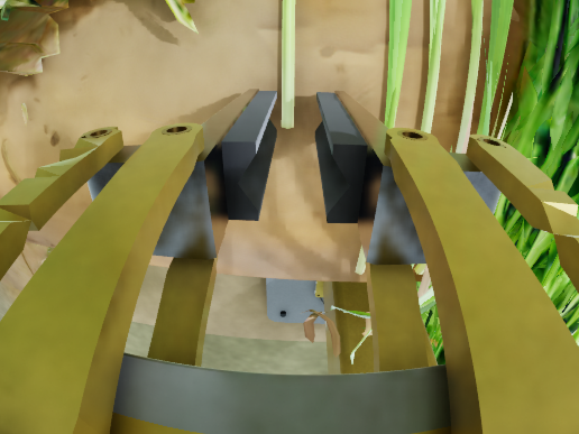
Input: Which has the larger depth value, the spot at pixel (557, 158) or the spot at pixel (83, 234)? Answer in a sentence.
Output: Out of the spot at pixel (557, 158) and the spot at pixel (83, 234), the one further from the camera is the spot at pixel (557, 158).
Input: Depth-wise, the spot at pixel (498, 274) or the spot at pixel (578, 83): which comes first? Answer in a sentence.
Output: Between the spot at pixel (498, 274) and the spot at pixel (578, 83), the lens is nearest to the spot at pixel (498, 274).
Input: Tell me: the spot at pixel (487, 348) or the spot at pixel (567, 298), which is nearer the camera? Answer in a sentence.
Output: When the spot at pixel (487, 348) and the spot at pixel (567, 298) are compared by distance to the camera, the closer is the spot at pixel (487, 348).
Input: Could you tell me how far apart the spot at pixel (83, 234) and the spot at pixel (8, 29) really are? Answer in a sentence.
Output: The actual distance between the spot at pixel (83, 234) and the spot at pixel (8, 29) is close to 0.156 meters.
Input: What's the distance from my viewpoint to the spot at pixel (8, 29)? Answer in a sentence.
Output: The estimated depth of the spot at pixel (8, 29) from the camera is 0.084 meters.
